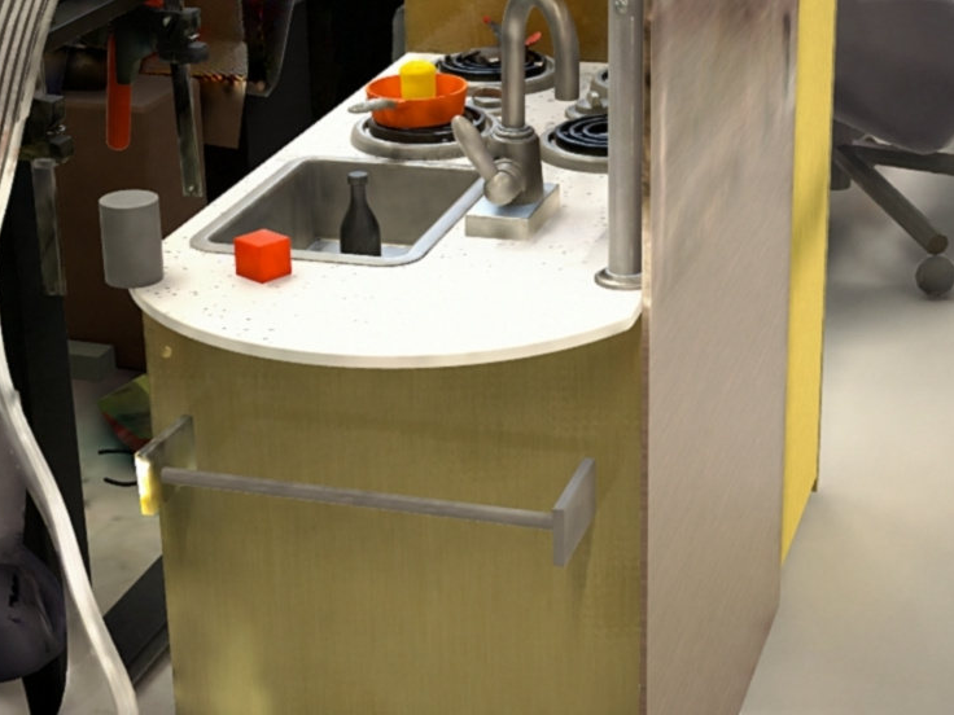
true width of the red block: 4 cm.
which farther the orange pan at (385,112) vs the red block: The orange pan.
the tap spout distance from viewpoint: 158 cm.
width (the grey cylinder at (140,216)): 4 cm.
